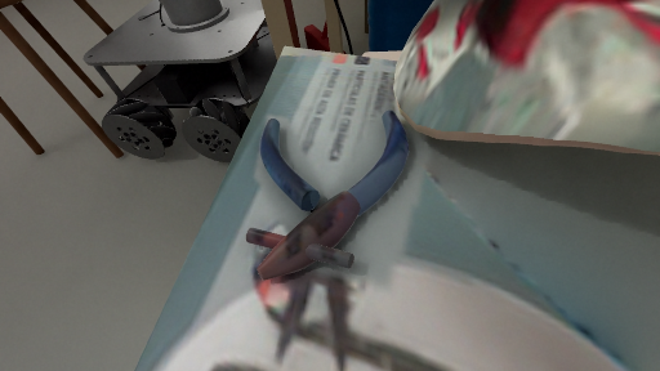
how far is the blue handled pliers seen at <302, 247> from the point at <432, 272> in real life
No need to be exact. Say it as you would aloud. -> five centimetres
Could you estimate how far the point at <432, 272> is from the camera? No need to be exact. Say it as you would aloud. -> eleven centimetres
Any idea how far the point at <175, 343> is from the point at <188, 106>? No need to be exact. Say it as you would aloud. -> eighty-seven centimetres
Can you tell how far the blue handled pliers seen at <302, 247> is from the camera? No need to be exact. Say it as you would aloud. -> twelve centimetres
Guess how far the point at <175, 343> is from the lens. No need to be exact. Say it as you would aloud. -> eleven centimetres
